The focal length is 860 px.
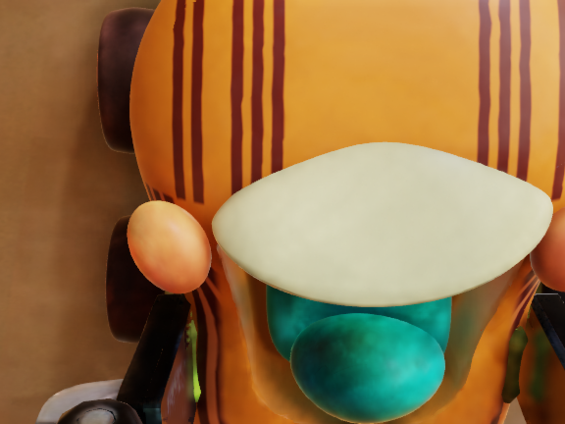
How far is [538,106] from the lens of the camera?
0.13 m

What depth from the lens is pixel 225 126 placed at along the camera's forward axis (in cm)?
12.9

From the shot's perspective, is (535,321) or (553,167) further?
(535,321)

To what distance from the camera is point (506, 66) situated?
0.411 ft

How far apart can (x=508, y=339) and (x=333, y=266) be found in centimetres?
4.4

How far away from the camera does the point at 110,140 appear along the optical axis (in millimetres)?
163

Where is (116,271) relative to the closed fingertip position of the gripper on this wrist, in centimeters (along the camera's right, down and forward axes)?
(-4.7, -1.0, 0.3)

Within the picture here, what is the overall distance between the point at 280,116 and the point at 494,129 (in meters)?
0.03

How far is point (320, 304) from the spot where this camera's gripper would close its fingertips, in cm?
1.6

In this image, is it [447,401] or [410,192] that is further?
[447,401]

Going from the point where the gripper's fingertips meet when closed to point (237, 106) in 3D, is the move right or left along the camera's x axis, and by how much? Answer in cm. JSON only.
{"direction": "left", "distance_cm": 2.1}

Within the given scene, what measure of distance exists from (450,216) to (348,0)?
0.114 ft

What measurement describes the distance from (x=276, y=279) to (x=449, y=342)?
0.170ft

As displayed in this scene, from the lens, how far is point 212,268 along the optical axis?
0.14 metres

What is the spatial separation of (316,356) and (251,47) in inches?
2.17

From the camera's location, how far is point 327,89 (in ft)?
0.41

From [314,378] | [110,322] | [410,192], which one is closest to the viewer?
[410,192]

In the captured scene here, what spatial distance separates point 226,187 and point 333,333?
0.118ft

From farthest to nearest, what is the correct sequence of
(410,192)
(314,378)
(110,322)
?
1. (110,322)
2. (314,378)
3. (410,192)

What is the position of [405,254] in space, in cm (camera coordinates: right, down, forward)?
(1.8, 0.6, 12.4)

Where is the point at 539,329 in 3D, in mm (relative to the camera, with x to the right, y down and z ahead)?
(44, 20, 147)

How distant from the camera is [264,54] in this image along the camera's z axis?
12.7 centimetres

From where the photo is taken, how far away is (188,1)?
5.22 inches

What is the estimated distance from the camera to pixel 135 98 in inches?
5.51

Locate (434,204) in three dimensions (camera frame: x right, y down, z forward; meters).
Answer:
(0.022, -0.001, 0.125)

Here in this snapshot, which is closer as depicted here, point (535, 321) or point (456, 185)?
point (456, 185)
